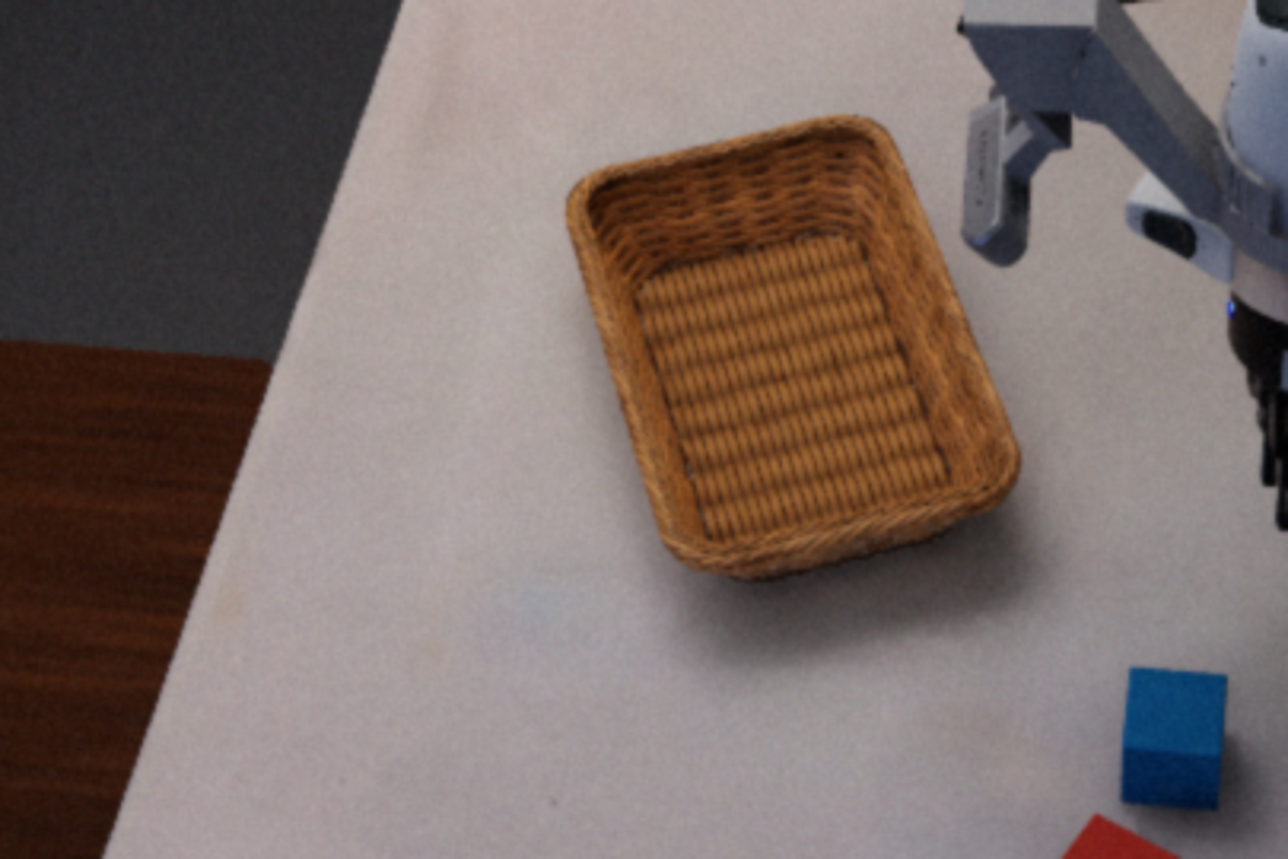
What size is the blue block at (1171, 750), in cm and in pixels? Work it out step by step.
Real span ≈ 6.9 cm
Opposite edges: (1167, 807), (1178, 671)
Span in pixels = √((1178 - 1167)² + (807 - 671)²) = 136 px
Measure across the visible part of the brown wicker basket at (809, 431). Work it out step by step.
Real span ≈ 19.3 cm
Opposite edges: (617, 400), (956, 298)
Span in pixels = √((956 - 617)² + (400 - 298)²) = 354 px
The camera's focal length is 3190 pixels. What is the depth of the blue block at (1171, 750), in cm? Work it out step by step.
Distance = focal length · real span / span in pixels = 3190 · 6.9 / 136 = 161.8 cm
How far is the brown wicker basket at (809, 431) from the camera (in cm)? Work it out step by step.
Distance = focal length · real span / span in pixels = 3190 · 19.3 / 354 = 173.9 cm
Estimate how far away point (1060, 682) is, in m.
1.655
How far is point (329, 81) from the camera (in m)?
3.088
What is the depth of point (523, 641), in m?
1.694
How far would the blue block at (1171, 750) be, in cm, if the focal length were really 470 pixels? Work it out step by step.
Distance = focal length · real span / span in pixels = 470 · 6.9 / 136 = 23.8 cm
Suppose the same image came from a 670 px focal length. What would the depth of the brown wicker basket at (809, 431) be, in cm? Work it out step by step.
Distance = focal length · real span / span in pixels = 670 · 19.3 / 354 = 36.5 cm
